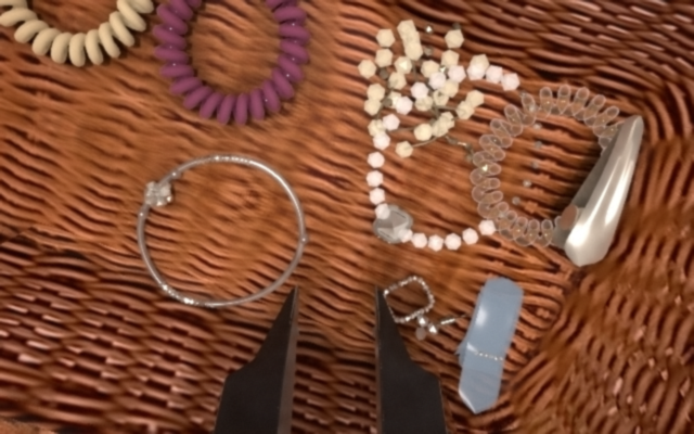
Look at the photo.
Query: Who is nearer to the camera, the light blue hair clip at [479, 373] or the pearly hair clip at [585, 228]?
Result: The pearly hair clip is in front.
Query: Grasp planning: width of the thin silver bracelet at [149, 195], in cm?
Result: 6.2 centimeters wide.
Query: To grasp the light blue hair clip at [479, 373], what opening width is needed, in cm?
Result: 1.6 centimeters, roughly.
